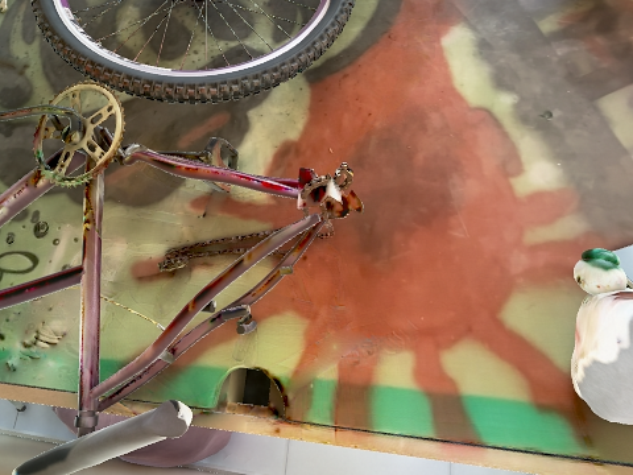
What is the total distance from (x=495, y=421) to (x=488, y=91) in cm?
56.9

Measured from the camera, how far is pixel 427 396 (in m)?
0.816

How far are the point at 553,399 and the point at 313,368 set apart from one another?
36.0 cm

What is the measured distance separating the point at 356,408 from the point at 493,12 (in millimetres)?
779

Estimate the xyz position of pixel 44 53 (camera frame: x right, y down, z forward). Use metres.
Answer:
(-0.635, -0.429, 1.161)

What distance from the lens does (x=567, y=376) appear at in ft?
2.626

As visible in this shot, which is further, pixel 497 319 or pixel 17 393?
pixel 17 393

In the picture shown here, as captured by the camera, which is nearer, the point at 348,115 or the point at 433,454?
the point at 433,454

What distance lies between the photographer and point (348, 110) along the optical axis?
0.998 metres

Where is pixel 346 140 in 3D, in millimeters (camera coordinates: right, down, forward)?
(55, -182, 978)

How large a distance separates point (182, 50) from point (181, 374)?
2.236 ft

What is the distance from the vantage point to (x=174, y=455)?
137.2 centimetres

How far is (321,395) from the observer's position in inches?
32.96

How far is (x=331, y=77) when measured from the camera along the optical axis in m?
1.027

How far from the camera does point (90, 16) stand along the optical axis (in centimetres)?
117.6

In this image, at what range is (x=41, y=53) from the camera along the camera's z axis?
116.2cm

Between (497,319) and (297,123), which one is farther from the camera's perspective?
(297,123)
